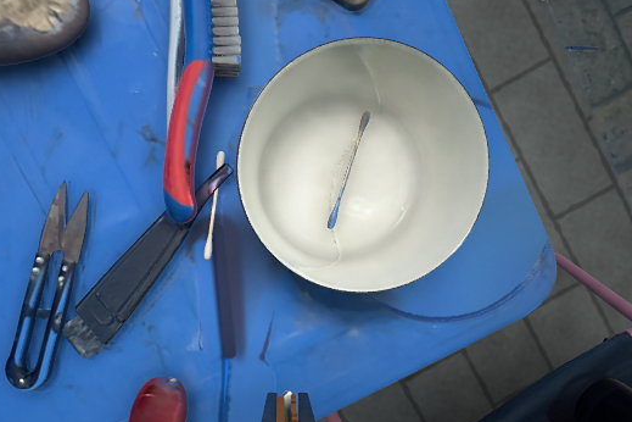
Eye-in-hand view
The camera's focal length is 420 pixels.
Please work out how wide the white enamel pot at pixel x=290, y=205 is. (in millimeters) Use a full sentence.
The physical width of the white enamel pot at pixel x=290, y=205 comes out to 115 mm.
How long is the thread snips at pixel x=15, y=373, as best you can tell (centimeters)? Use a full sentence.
The overall length of the thread snips at pixel x=15, y=373 works out to 10 cm.
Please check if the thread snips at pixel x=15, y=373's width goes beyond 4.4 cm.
no
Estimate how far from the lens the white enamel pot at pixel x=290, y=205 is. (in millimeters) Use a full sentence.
The range from the camera to the white enamel pot at pixel x=290, y=205 is 243 mm.
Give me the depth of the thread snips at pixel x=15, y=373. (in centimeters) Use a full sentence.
Along the camera's viewing axis, the thread snips at pixel x=15, y=373 is 24 cm out.
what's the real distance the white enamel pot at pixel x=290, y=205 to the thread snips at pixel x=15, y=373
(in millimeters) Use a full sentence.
The estimated distance from the thread snips at pixel x=15, y=373 to the white enamel pot at pixel x=290, y=205 is 187 mm.
